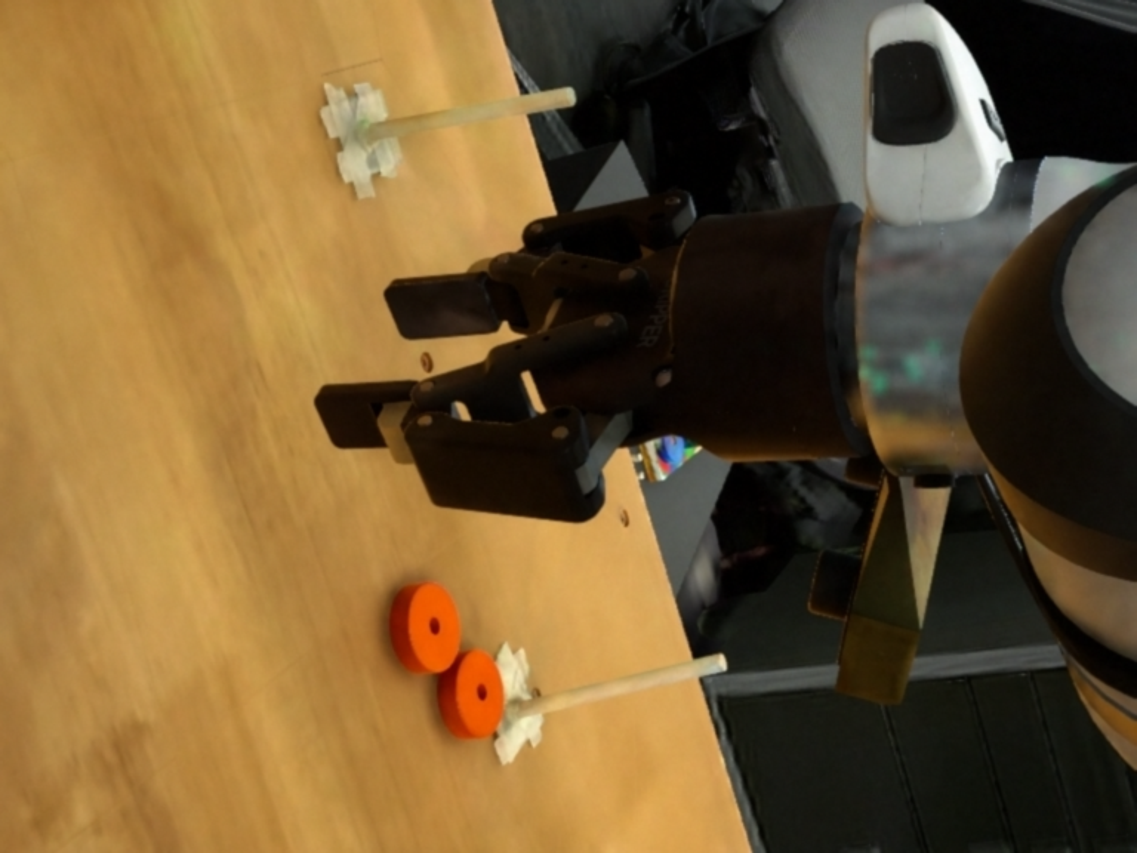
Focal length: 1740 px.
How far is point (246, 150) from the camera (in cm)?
66.6
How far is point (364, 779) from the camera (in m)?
0.667
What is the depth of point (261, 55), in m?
0.684
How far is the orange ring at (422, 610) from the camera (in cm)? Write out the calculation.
True size ≈ 3.7 cm
Edge pixels: (424, 582), (424, 673)
Apparent size = 673 − 582 = 91 px
Distance = focal length × true size ÷ apparent size = 1740 × 3.7 ÷ 91 = 70.7 cm
